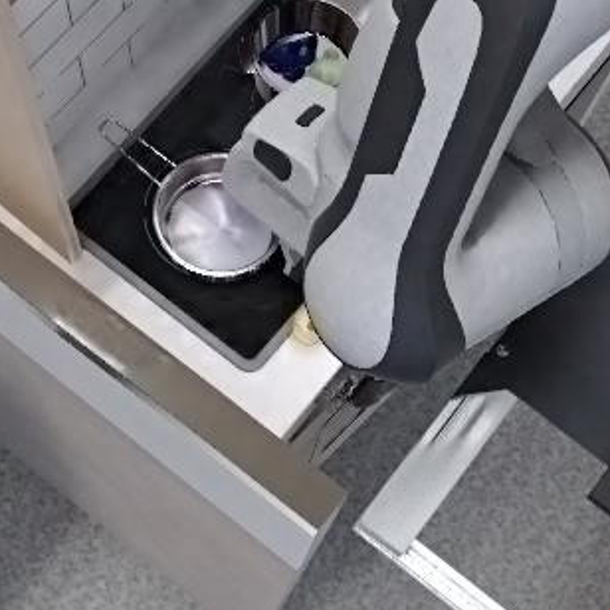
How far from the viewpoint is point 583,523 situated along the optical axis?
150.5 cm

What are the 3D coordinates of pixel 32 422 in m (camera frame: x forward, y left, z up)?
(1.137, 0.274, -0.119)

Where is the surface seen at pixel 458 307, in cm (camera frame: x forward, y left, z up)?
(56.2, -7.5, -0.2)

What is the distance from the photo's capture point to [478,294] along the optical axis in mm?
568

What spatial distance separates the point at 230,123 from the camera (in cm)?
90.1

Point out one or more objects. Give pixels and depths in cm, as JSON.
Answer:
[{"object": "silver metal pot", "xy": [218, 248], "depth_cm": 86.3}]

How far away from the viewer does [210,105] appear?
2.969ft

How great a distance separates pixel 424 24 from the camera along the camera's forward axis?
18.93 inches

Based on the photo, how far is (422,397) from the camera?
5.090ft

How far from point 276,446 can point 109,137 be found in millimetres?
330

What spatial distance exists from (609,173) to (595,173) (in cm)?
1.2

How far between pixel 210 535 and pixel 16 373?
8.50 inches

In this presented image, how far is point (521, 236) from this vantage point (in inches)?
22.82

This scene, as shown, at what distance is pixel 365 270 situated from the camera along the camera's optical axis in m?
0.552
